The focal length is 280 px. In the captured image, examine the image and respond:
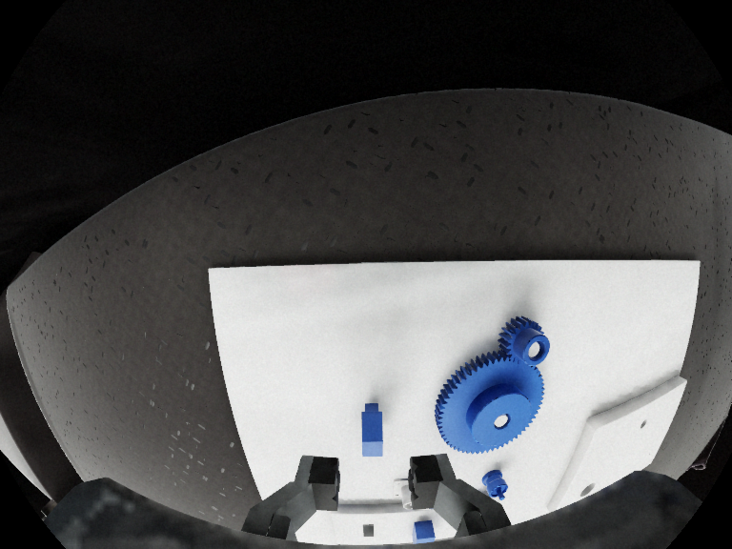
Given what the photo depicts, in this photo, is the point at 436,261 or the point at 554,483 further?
the point at 554,483

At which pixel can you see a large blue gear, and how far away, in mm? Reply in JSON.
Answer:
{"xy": [501, 389], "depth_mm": 115}

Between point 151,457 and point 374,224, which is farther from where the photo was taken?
point 151,457

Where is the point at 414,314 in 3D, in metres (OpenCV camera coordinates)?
(0.022, 0.018, 0.126)

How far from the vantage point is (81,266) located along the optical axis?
12.7cm

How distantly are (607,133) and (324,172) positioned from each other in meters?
0.177

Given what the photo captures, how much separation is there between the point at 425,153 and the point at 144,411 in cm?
24.5

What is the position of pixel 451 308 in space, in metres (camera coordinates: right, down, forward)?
(0.040, 0.016, 0.126)

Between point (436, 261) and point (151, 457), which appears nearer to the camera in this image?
point (436, 261)

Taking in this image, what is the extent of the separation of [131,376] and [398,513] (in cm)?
20.3

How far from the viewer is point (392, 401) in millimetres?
132

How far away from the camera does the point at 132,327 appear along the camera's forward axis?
0.132 m

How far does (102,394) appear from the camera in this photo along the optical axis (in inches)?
5.56

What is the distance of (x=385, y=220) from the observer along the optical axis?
0.124m

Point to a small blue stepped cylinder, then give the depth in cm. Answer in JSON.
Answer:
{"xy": [491, 479], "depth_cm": 13.4}

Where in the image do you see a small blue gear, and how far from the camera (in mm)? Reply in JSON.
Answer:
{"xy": [524, 335], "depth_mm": 112}

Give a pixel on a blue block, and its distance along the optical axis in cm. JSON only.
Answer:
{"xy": [375, 421], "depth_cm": 11.6}

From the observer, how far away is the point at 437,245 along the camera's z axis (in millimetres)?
127

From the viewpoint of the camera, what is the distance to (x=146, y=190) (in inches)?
4.84

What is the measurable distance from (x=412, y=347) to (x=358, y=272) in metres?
0.044

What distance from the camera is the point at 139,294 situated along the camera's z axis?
129 millimetres
